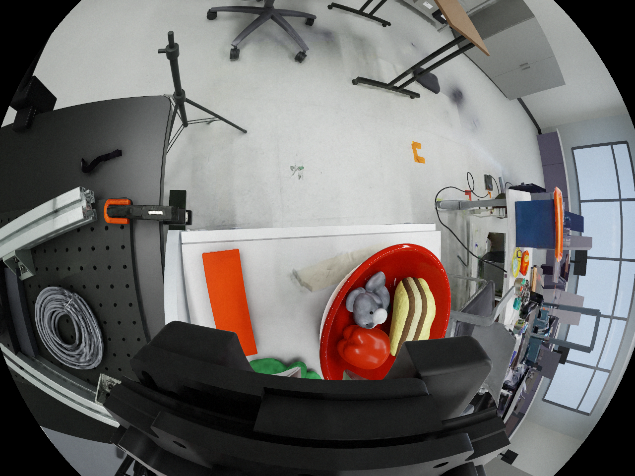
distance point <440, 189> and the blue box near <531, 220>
Approximately 0.726 meters

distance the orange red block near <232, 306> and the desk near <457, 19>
Approximately 1.363 meters

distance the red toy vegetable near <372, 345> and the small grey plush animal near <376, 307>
Approximately 0.038 meters

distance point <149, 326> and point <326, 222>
Approximately 0.941 meters

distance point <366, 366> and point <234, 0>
Approximately 1.843 meters

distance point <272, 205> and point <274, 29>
Approximately 1.096 meters

